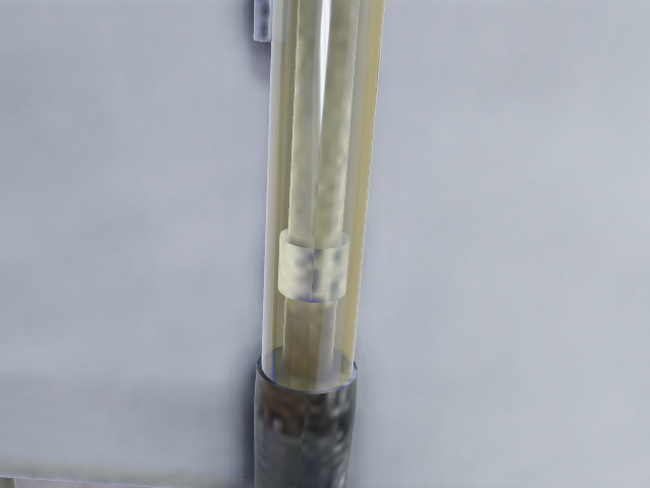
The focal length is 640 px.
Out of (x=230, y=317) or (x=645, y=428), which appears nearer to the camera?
(x=230, y=317)

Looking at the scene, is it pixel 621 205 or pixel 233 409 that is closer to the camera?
pixel 233 409

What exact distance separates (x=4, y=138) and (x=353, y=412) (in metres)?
0.04

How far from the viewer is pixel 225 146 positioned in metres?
0.06

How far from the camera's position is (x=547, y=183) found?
0.09 metres

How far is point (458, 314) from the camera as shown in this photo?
8.5 cm

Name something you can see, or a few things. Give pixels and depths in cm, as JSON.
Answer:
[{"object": "pen", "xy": [303, 222], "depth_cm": 5.7}]

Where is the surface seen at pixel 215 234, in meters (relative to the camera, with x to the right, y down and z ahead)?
(-0.011, -0.001, 0.064)

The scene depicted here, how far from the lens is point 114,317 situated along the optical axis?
0.203 ft

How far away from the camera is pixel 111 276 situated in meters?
0.06

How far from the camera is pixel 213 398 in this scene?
71 millimetres

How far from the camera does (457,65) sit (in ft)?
0.24

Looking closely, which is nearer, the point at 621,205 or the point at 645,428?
the point at 621,205

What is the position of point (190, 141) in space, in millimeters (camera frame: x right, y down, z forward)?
(-13, -10, 60)

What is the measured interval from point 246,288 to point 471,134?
32mm

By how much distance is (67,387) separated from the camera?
0.203 ft

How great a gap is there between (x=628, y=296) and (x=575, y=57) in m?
0.04

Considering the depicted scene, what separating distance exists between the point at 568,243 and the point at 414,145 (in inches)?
1.27
